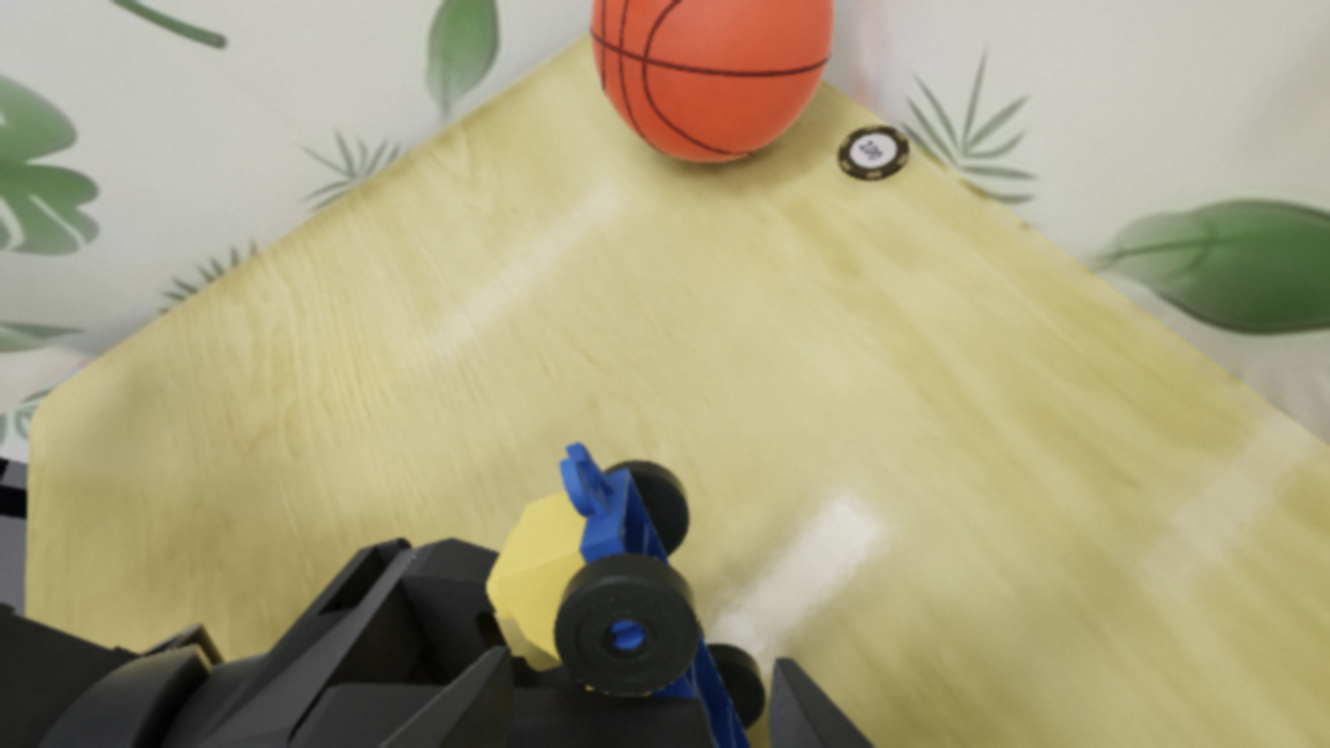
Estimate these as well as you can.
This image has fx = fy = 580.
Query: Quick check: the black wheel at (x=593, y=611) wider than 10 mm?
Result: Yep.
